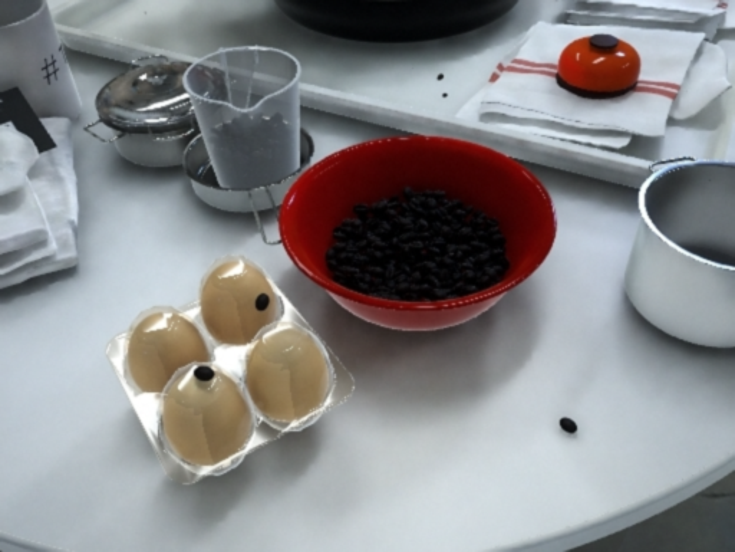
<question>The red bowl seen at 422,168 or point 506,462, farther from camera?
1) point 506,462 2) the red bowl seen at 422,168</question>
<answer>2)</answer>
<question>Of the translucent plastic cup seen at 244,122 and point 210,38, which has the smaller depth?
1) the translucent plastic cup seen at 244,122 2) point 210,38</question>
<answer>1)</answer>
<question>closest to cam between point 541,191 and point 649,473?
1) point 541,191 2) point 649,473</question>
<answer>2)</answer>
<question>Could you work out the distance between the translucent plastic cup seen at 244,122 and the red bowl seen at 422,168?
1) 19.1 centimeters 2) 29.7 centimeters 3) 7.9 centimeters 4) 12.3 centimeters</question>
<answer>4)</answer>
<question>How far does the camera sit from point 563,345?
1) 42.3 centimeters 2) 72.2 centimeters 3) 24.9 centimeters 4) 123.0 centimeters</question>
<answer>1)</answer>
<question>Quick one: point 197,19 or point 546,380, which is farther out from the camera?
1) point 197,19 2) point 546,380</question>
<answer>1)</answer>
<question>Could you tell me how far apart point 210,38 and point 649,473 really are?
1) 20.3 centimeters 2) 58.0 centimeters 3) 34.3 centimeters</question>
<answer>2)</answer>
